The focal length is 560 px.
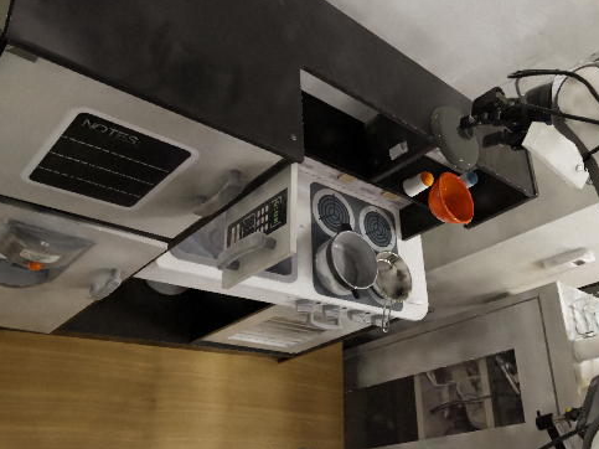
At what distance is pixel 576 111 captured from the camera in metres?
0.586

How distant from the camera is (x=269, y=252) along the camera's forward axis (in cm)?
67.9

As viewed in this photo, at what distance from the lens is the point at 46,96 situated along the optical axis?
600mm

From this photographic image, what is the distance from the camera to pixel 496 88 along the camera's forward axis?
79.6cm

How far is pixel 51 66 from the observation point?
0.563 meters

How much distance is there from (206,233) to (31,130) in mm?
482

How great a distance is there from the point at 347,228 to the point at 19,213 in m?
0.572

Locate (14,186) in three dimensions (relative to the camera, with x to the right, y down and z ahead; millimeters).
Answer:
(-327, -42, 752)

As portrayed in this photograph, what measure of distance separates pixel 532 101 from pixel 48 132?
0.601 m

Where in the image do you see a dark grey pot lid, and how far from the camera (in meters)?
[464,159], 0.906 meters

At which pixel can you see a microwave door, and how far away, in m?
(274, 204), 0.700 m

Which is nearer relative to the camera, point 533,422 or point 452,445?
point 533,422

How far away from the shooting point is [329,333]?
1399 mm

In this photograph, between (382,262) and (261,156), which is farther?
(382,262)

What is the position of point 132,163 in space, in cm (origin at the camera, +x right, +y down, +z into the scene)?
(-18.5, -6.9, 70.2)

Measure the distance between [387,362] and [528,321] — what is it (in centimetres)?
52.9

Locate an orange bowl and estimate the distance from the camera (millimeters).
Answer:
(448,202), 1139 millimeters

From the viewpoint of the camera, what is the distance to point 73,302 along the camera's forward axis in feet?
3.572

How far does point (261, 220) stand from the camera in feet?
2.351

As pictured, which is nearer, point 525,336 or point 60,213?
point 60,213
